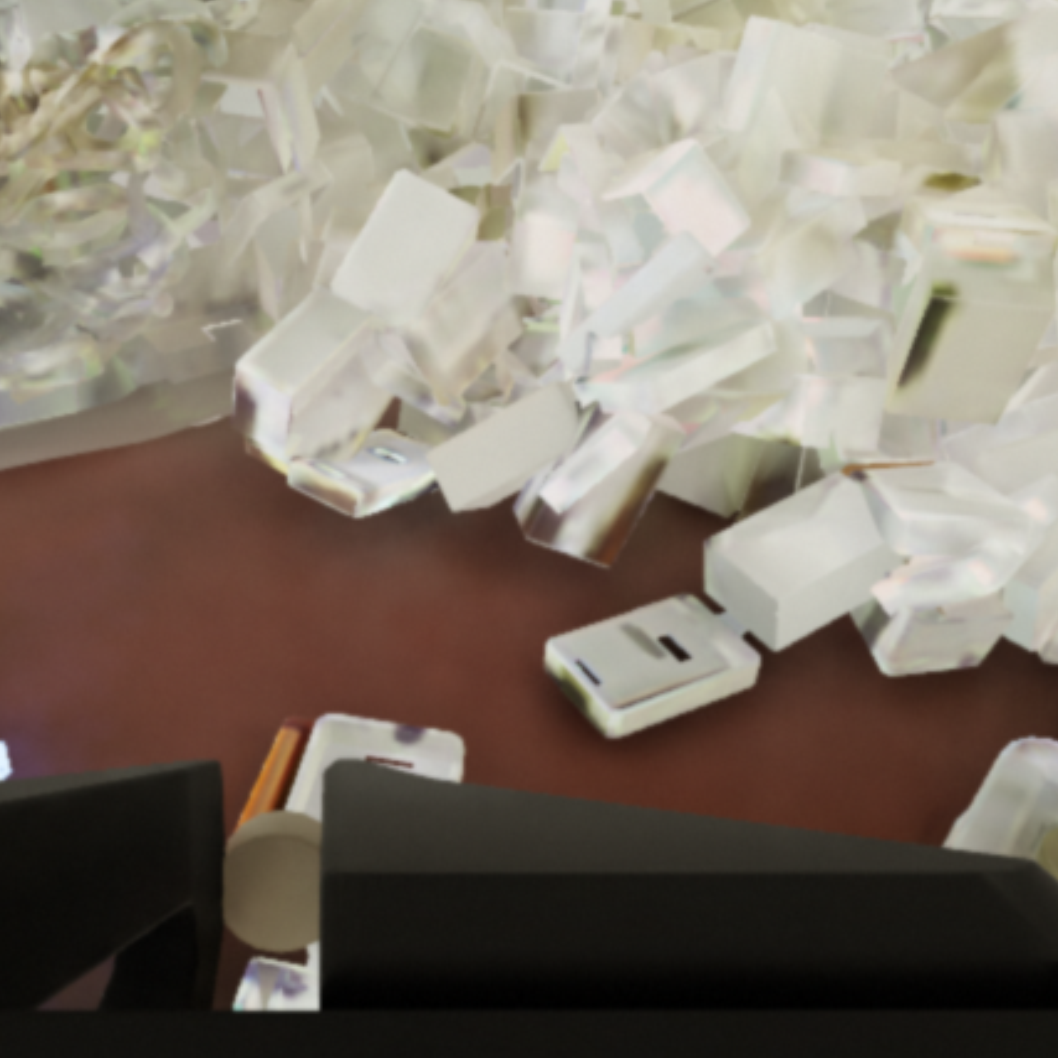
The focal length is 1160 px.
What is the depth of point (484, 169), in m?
0.257
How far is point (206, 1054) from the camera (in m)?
0.021
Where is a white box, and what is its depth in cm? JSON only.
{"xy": [806, 551], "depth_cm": 17.6}
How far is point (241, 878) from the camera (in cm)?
10.0
